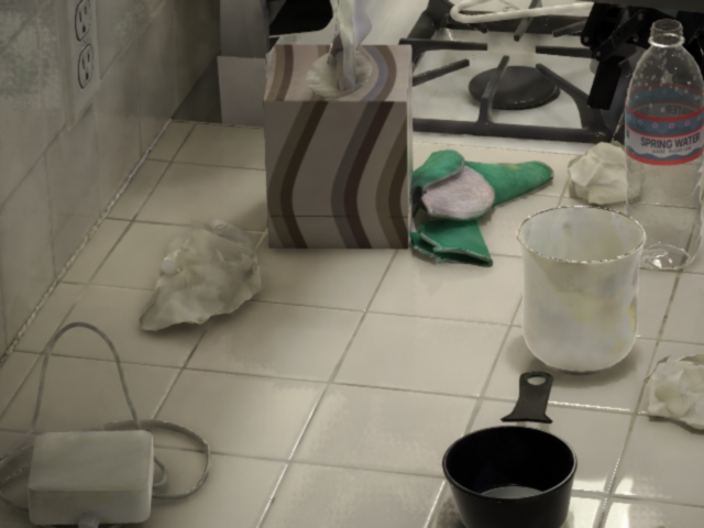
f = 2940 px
Input: I'd like the distance from the camera to the striped tissue box located at 344,146.
Output: That's 2.27m.
Input: I'd like the distance from the camera to the clear plastic water bottle located at 671,235.
Output: That's 2.25m.
Input: I'd like the distance from the camera to the small black pot located at 520,471.
Output: That's 1.99m.
Input: I'd like the distance from the camera to the green cloth located at 486,184.
Output: That's 2.37m.
Input: I'd like the distance from the camera to the white power adapter located at 79,463.
Output: That's 1.97m.
